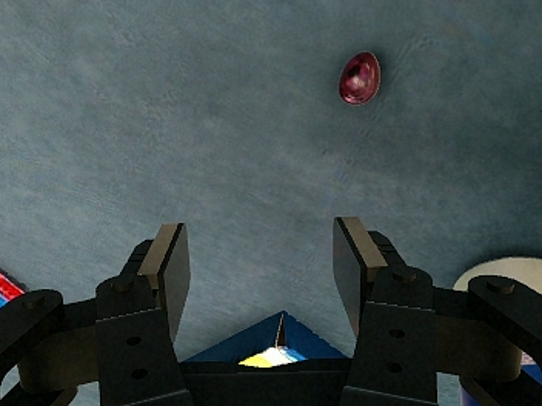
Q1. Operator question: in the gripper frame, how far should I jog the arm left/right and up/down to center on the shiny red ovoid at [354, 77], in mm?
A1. right by 39 mm, then up by 48 mm

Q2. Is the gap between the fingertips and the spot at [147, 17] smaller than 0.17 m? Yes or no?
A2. yes

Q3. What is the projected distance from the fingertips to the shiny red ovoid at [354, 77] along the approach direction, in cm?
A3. 7 cm

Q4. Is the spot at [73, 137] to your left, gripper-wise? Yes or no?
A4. yes

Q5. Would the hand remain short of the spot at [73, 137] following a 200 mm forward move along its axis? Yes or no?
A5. no

